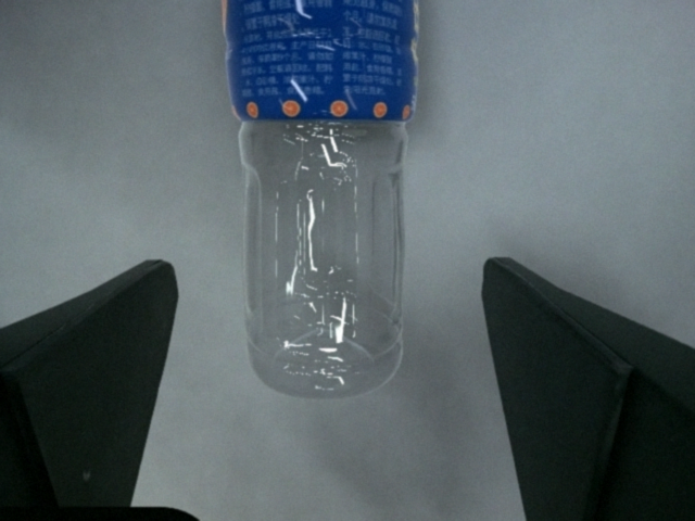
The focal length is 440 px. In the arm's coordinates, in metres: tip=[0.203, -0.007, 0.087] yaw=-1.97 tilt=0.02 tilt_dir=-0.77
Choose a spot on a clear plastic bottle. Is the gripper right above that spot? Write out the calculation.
Clear plastic bottle: at (340, 287)
Where the gripper would land: (333, 283)
Gap right in the picture ≈ 0.003 m
Gap up in the picture ≈ -0.001 m
Picture right, in the arm's axes = (cos(yaw), sin(yaw)) = (cos(-1.97), sin(-1.97)) = (-0.389, -0.921)
Picture up, in the arm's axes = (-sin(yaw), cos(yaw)) = (0.921, -0.389)
Move = gap right · picture right + gap up · picture up = 0.003 · (-0.389, -0.921) + (-0.001) · (0.921, -0.389) = (-0.002, -0.002) m
Target = tip + move = (0.203, -0.007) + (-0.002, -0.002) = (0.201, -0.009) m
Length of the move = √((-0.002)² + (-0.002)²) = 0.003 m
Lined up (within 0.02 m)? 0.003 < 0.02, so yes
